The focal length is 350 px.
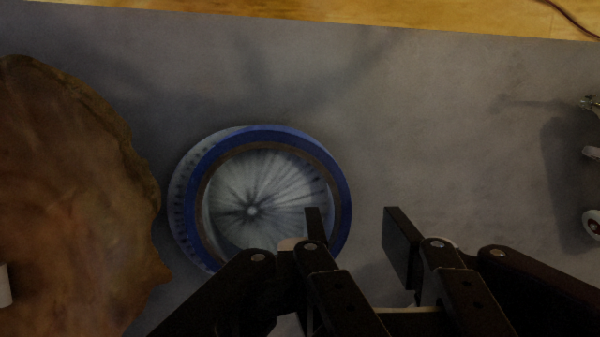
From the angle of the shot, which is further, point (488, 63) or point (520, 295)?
point (488, 63)

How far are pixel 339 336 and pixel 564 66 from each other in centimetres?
22.8

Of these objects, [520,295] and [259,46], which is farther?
[259,46]

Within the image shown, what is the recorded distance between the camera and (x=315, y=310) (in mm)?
98

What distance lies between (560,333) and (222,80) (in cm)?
18.7

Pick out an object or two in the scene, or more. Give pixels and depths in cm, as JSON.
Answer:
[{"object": "blue ring", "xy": [302, 143], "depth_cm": 18.3}]

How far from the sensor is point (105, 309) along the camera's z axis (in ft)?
0.634

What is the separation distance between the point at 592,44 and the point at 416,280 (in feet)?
0.638

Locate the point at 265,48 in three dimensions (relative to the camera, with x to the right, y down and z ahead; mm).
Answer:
(-20, -69, 201)

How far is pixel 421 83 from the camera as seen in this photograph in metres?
0.211

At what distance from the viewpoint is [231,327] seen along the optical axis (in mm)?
96

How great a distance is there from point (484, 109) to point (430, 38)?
0.185 ft

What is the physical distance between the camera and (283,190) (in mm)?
214

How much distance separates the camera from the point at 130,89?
0.203 m

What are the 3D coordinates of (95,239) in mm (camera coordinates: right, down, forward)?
(-119, 41, 203)

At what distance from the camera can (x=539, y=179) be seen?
231mm

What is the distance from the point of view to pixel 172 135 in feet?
0.692

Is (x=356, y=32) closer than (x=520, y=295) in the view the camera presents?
No
